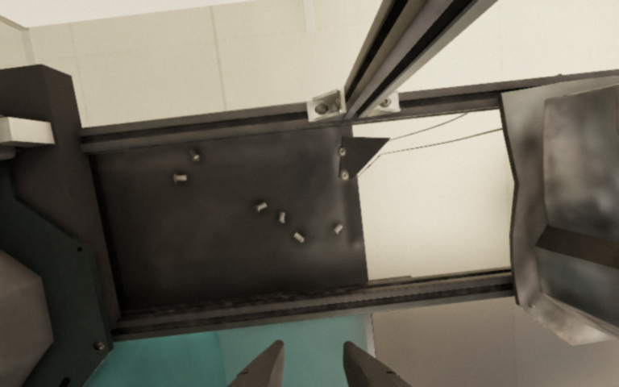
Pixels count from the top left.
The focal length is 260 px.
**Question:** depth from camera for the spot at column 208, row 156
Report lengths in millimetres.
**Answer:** About 240 millimetres.

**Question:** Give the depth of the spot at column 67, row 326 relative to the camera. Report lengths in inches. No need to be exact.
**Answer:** About 8 inches.

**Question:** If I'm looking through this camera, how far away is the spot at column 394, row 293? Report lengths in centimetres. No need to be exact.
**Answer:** About 23 centimetres.

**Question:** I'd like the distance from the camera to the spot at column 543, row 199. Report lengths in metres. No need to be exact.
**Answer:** About 0.23 metres.

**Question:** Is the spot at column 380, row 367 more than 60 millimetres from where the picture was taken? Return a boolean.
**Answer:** True

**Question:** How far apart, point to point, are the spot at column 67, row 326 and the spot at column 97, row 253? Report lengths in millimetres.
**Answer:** About 58 millimetres.

